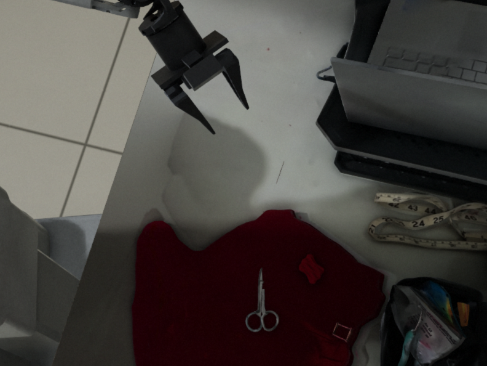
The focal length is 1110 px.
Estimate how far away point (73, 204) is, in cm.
245.5
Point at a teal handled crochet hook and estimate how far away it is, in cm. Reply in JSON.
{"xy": [404, 360], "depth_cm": 139.7}
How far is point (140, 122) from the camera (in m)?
1.664
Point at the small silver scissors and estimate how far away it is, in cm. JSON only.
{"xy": [261, 297], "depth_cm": 152.0}
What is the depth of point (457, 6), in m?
1.573
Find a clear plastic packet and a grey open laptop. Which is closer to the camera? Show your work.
Clear plastic packet: at (433, 340), depth ~ 137.3 cm
Grey open laptop: at (430, 82), depth ~ 124.8 cm
Depths: 124.8 < 137.3
Closer: grey open laptop
